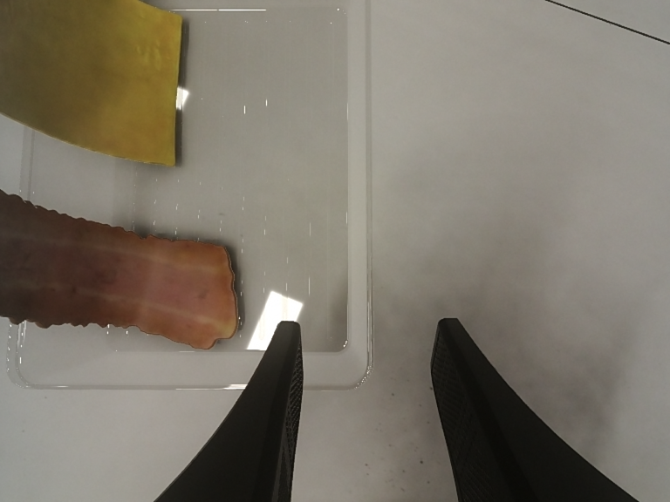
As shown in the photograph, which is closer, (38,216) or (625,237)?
(38,216)

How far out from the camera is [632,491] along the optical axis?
0.191m

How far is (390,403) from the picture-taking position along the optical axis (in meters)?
0.197

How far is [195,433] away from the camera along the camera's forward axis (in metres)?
0.197

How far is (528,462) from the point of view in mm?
77

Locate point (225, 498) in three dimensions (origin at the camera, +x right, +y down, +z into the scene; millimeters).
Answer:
(-19, 42, 70)

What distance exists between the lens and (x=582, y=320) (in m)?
0.199

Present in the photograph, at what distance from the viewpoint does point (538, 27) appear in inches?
8.42

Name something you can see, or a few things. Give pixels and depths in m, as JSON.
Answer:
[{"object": "bacon slice", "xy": [173, 287], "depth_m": 0.197}]

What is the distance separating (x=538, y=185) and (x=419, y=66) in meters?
0.086

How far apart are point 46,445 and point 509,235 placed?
0.247m

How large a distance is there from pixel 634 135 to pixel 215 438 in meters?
0.236

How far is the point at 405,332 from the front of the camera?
20.0 cm

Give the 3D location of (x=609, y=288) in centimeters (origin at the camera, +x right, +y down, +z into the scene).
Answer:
(13.4, 1.9, 20.0)

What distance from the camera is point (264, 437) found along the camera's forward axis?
0.083 metres

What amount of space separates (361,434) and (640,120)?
0.210 metres

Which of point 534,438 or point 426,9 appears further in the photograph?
point 426,9

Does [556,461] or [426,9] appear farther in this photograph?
[426,9]
